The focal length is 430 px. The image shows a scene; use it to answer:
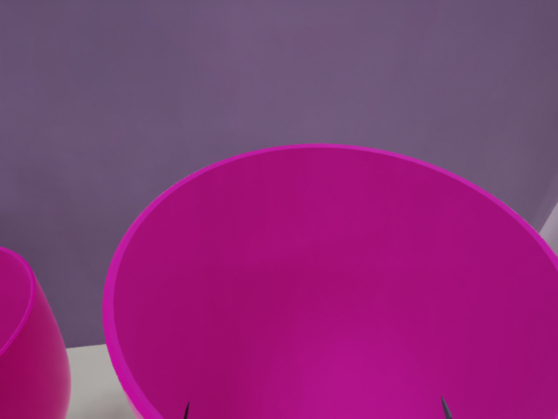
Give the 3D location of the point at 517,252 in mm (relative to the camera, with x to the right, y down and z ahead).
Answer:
(48, 9, 86)

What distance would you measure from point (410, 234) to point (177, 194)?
0.061m

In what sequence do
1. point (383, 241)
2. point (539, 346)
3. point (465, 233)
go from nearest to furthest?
1. point (539, 346)
2. point (465, 233)
3. point (383, 241)

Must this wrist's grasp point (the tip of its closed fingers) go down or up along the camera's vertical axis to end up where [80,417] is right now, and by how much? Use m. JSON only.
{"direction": "down", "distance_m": 0.087}

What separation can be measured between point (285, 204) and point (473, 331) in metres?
0.057

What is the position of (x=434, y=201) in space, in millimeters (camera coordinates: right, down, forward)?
(38, -2, 104)

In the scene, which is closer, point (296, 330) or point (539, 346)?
point (539, 346)

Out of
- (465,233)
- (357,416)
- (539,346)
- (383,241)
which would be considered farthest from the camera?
(357,416)

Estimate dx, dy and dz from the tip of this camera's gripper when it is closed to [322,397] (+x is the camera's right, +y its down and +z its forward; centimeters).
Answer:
(0.5, 1.2, 2.3)

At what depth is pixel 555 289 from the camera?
0.075 m

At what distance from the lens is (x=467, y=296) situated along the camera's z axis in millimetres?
104

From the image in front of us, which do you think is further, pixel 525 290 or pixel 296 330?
pixel 296 330

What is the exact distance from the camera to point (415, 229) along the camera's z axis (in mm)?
111

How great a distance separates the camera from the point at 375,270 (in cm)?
12.6

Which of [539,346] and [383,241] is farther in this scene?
[383,241]

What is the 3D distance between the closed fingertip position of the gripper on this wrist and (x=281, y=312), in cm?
2.7

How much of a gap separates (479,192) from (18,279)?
187 mm

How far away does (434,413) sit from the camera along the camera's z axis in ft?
0.391

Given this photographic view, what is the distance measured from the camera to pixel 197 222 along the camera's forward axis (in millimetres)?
104

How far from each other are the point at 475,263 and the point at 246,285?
64 millimetres

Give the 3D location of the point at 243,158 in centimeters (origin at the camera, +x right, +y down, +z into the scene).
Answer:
(-0.9, -1.2, 10.4)

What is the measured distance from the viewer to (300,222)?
0.122m

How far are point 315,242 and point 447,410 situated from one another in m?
0.057

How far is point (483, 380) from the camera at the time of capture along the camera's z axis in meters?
0.099

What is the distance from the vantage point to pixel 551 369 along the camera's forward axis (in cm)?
7.0

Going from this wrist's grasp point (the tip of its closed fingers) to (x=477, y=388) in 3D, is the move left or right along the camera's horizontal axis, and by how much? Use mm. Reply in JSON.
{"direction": "right", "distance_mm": 37}
